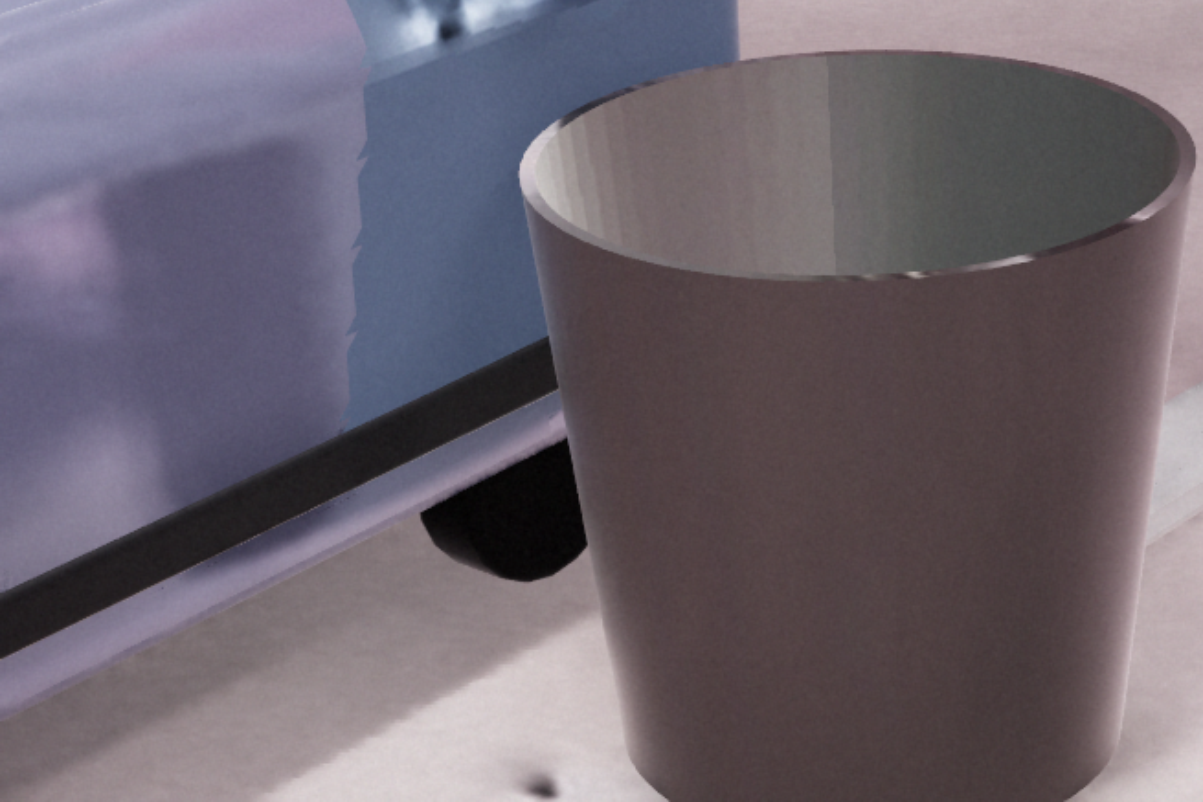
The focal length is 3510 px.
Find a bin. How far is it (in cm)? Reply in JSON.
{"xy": [777, 367], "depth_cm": 147.4}
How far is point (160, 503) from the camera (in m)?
1.535
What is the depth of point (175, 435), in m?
1.532
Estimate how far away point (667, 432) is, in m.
1.517
